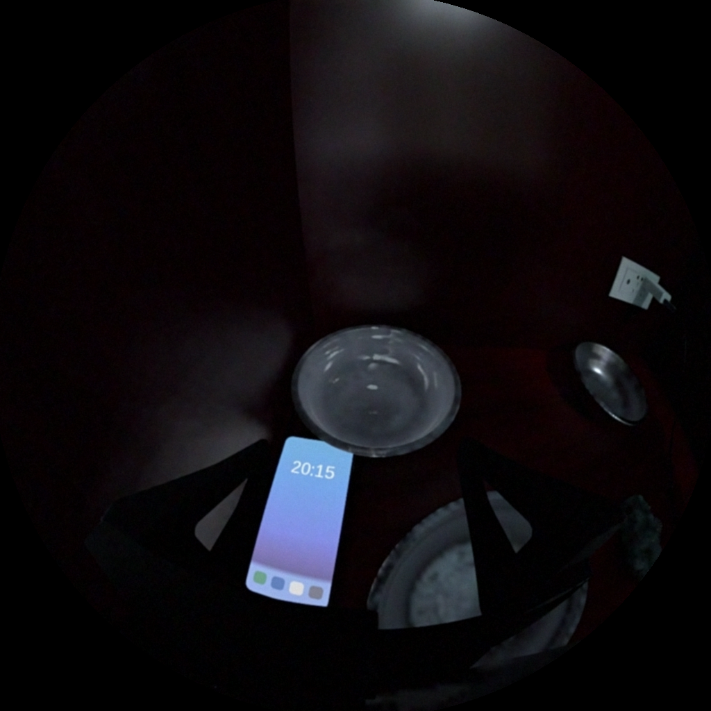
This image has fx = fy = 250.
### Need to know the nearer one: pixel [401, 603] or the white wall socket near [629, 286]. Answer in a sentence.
In the depth comparison of pixel [401, 603] and the white wall socket near [629, 286], the closer one is pixel [401, 603].

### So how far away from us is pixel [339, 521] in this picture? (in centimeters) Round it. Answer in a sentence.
From where the picture was taken, pixel [339, 521] is about 18 cm away.

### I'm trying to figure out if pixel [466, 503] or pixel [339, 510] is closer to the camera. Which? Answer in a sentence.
For pixel [466, 503] versus pixel [339, 510], closer to the camera is pixel [466, 503].

